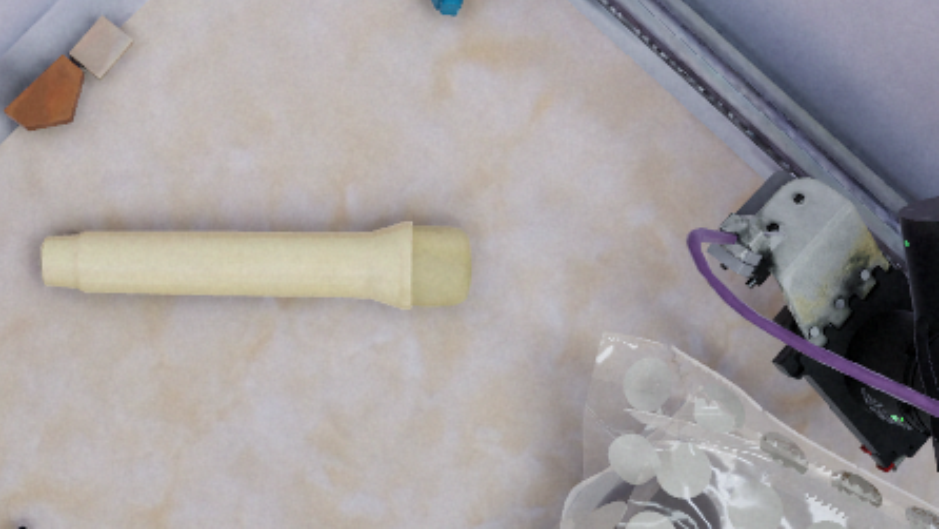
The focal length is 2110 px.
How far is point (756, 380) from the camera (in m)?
1.202
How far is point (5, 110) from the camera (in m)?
1.200
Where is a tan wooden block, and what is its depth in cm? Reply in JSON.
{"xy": [100, 41], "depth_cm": 121.5}
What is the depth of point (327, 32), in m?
1.229
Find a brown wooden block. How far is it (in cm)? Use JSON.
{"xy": [41, 98], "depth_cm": 120.2}
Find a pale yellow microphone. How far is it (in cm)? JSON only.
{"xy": [304, 262], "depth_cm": 116.3}
